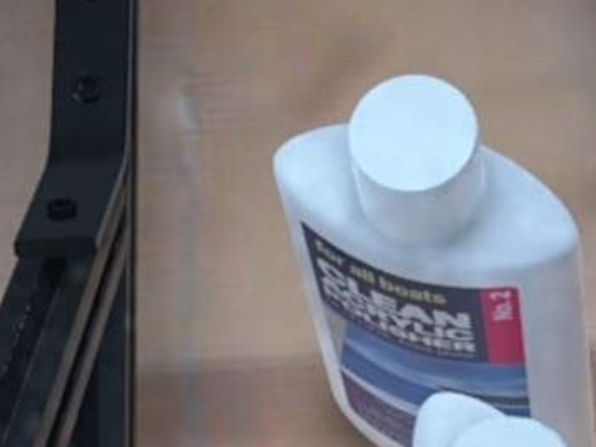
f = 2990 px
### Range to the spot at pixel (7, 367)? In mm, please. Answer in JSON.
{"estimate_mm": 679}

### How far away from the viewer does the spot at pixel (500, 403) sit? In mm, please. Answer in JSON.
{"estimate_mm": 698}

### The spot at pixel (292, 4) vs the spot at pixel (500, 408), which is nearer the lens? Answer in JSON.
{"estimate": "spot at pixel (500, 408)"}

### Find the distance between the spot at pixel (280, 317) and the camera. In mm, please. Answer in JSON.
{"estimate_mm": 785}

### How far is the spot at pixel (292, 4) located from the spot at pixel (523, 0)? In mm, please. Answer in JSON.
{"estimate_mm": 63}

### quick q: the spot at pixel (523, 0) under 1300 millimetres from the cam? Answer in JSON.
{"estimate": true}

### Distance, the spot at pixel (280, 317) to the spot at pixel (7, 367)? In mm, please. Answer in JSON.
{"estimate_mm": 123}

